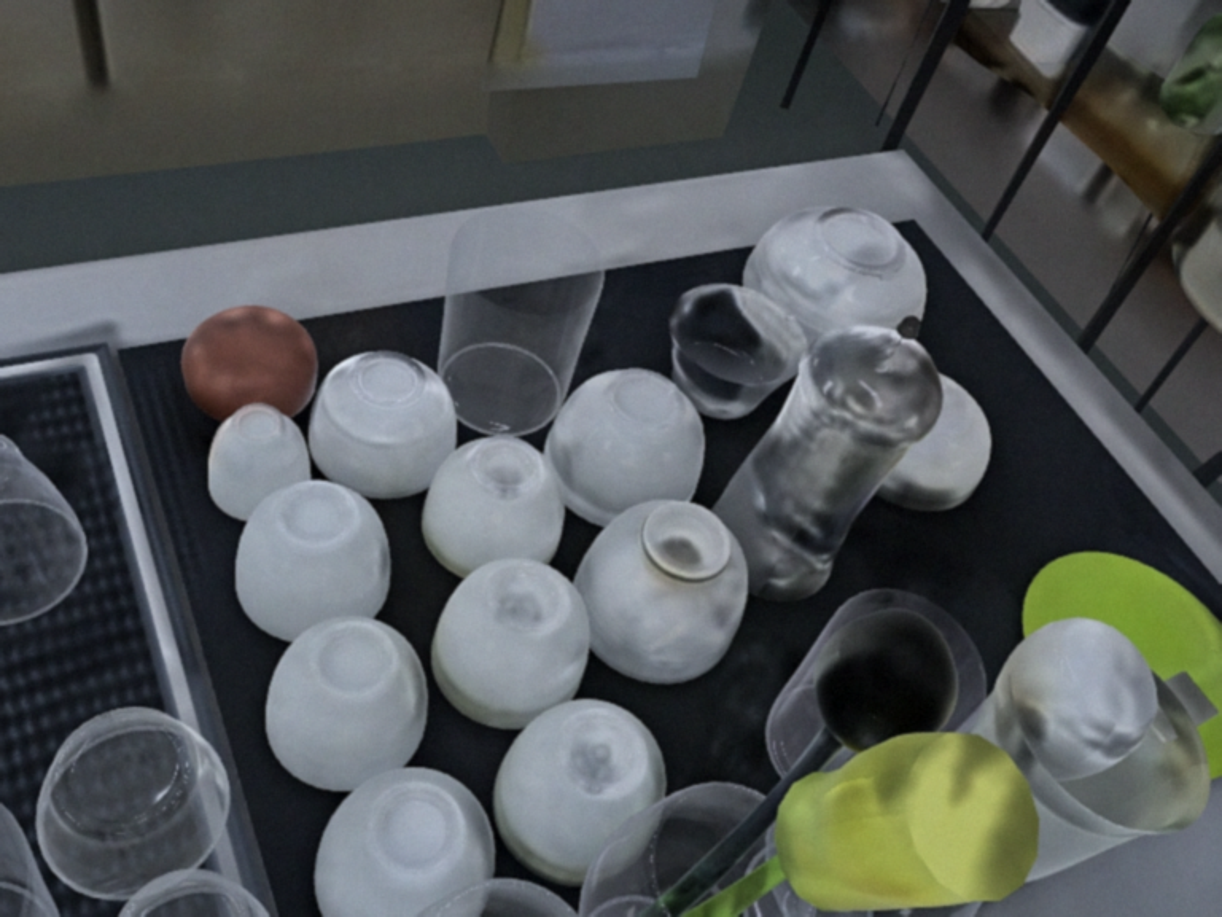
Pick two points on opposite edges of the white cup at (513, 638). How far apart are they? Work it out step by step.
Real size ≈ 8.4 cm
Opposite edges: (485, 724), (539, 562)
Size in the image = sqrt((539 - 485)^2 + (724 - 562)^2) = 171 px
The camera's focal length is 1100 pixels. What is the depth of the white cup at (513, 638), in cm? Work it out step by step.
Depth = focal length * real size / size in the image = 1100 * 8.4 / 171 = 54.0 cm
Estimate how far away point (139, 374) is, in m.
0.616
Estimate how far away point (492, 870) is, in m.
0.470
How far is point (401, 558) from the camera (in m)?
0.582
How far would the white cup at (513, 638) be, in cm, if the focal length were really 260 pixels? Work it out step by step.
Depth = focal length * real size / size in the image = 260 * 8.4 / 171 = 12.8 cm
